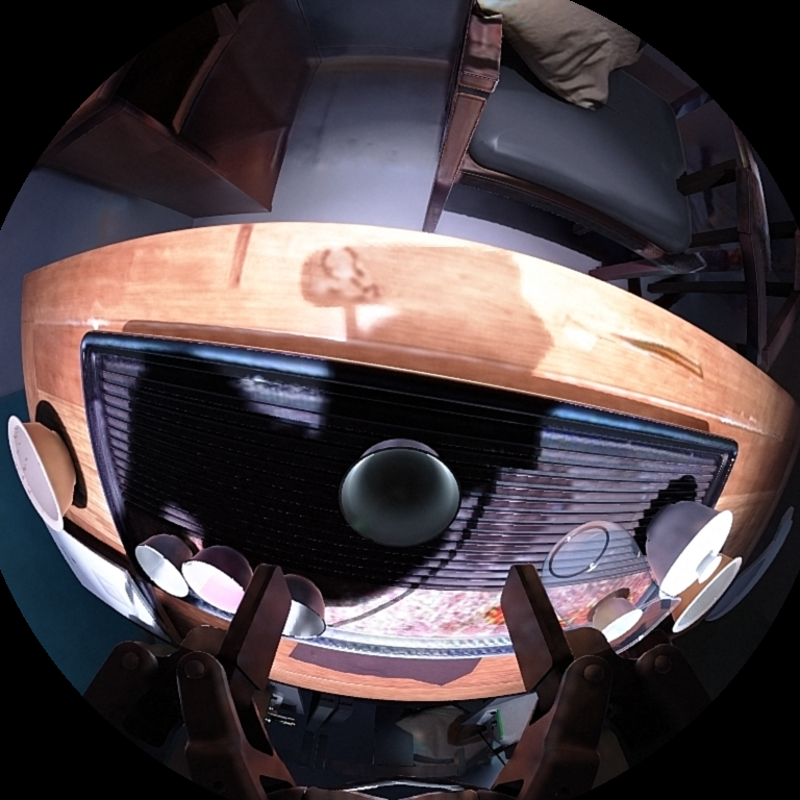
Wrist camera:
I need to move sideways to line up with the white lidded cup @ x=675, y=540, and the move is 21 centimeters right.
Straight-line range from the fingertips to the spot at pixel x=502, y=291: 18 centimeters.
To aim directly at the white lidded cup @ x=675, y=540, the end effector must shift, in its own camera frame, down.
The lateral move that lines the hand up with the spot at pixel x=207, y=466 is 13 centimeters left.
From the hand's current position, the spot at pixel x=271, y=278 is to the left.
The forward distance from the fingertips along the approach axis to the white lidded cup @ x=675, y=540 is 3 centimeters.
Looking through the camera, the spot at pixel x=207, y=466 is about 17 centimeters away.
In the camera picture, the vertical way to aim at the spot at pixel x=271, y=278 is up.
